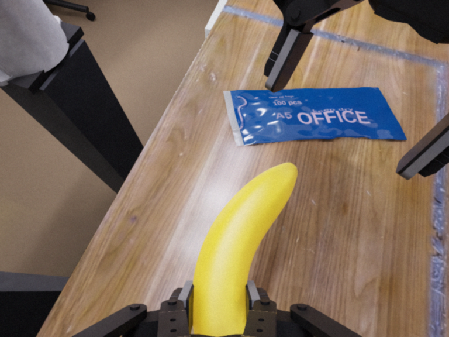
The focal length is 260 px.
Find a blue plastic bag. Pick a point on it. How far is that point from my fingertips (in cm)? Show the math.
Where the fingertips would meet: at (219, 298), depth ≈ 17.8 cm
Blue plastic bag: at (328, 113), depth ≈ 46.2 cm
Ahead = object depth - fingertip depth = 46.2 - 17.8 = 28.4 cm
Right of the fingertips ≈ 18.5 cm
Down from the fingertips ≈ -18.3 cm
Distance = √(ahead² + right² + down²) = √(28.4² + 18.5² + (-18.3)²) = 38.5 cm
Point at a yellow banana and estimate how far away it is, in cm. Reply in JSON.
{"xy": [217, 275], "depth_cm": 16.3}
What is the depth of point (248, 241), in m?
0.175
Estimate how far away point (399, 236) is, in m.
0.383
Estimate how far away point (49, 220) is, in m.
1.259
